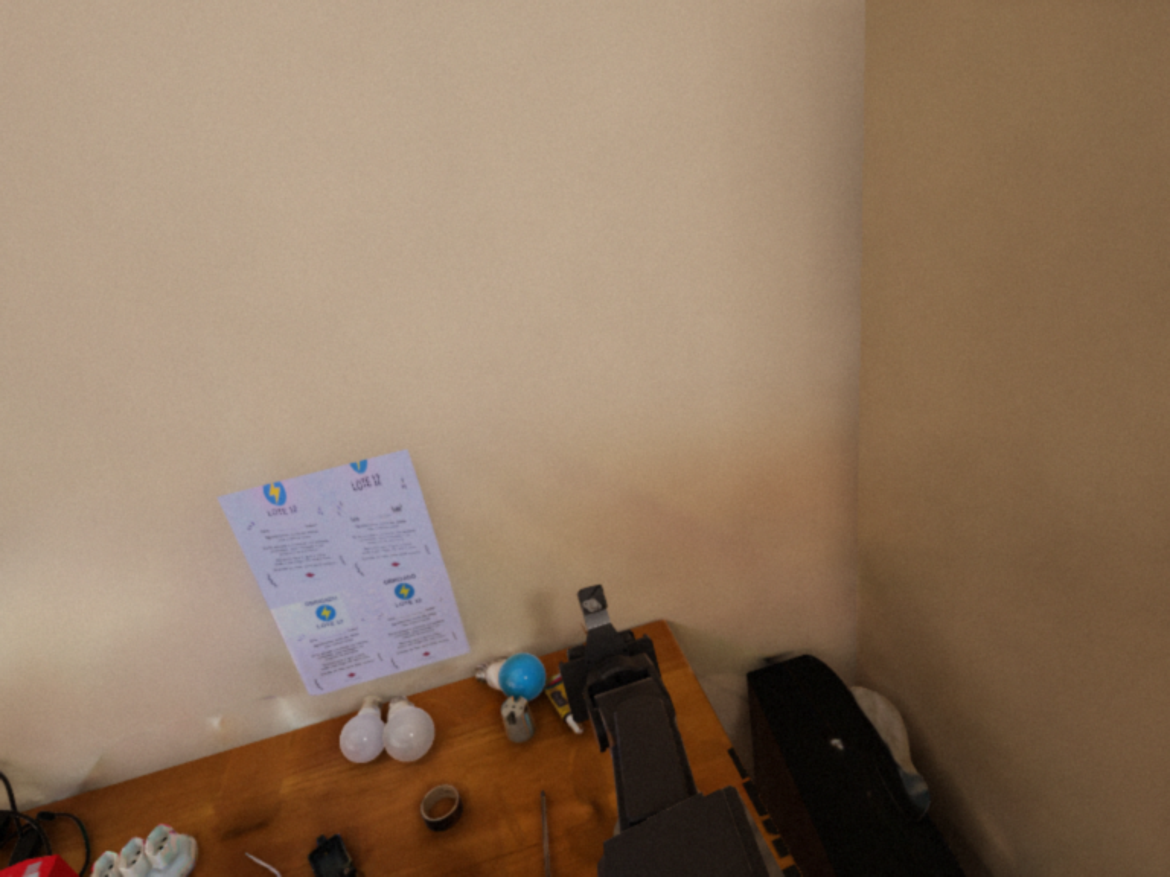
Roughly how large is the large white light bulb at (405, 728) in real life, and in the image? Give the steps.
Physical size: about 5.7 cm
Edges: (385, 725), (433, 734)
Size in pixels = sqrt((433 - 385)^2 + (734 - 725)^2) = 49 px
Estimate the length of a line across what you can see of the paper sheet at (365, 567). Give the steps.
Physical size: about 20.7 cm
Edges: (265, 598), (438, 545)
Size in pixels = sqrt((438 - 265)^2 + (598 - 545)^2) = 181 px
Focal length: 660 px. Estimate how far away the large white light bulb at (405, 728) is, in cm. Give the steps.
Distance from the camera = focal length * physical size / size in pixels = 660 * 5.7 / 49 = 76.8 cm
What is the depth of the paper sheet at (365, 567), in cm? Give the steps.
Distance from the camera = focal length * physical size / size in pixels = 660 * 20.7 / 181 = 75.5 cm
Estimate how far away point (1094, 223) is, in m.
0.48
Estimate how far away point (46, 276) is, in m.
0.59
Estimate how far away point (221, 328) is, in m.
0.64
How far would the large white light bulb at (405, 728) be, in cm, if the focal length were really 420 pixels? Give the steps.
Distance from the camera = focal length * physical size / size in pixels = 420 * 5.7 / 49 = 48.9 cm
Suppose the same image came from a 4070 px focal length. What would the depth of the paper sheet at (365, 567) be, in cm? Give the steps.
Distance from the camera = focal length * physical size / size in pixels = 4070 * 20.7 / 181 = 465.5 cm
